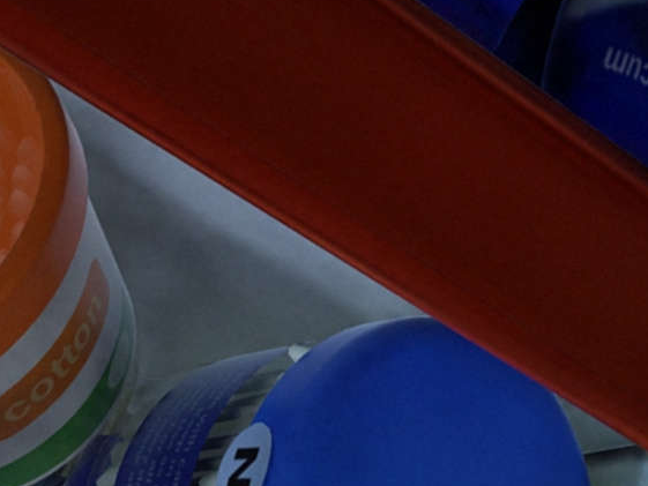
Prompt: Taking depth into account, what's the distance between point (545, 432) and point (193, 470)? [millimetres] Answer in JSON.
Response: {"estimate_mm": 62}

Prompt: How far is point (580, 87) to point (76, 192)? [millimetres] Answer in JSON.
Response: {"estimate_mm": 269}

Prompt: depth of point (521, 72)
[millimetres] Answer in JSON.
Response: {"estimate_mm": 420}

